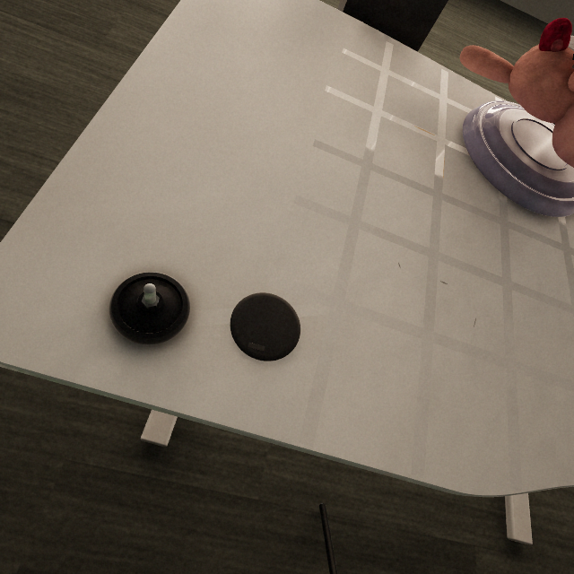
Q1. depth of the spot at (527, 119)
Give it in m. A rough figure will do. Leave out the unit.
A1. 0.51

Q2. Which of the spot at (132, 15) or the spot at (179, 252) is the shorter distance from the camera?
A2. spot at (179, 252)

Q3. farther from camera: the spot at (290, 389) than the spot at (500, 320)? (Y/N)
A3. N

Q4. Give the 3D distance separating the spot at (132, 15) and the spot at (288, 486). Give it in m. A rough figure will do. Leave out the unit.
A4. 1.72

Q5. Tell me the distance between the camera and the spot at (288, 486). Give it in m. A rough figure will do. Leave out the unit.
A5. 0.90

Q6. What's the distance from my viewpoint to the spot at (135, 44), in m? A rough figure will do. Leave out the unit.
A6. 1.40

